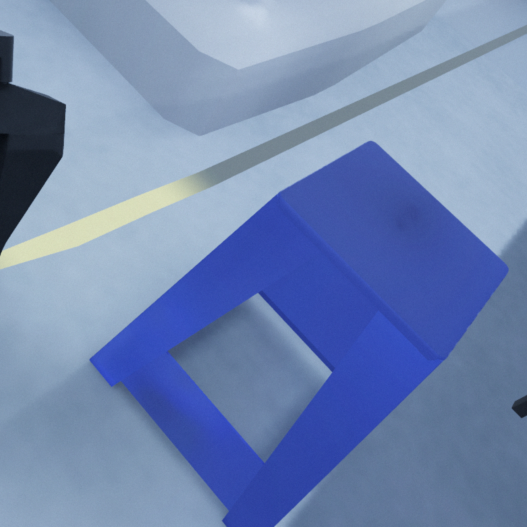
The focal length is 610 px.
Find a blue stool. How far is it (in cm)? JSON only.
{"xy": [382, 277], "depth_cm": 69.2}
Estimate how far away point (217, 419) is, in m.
0.87
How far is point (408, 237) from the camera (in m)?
0.76
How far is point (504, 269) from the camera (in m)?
0.81
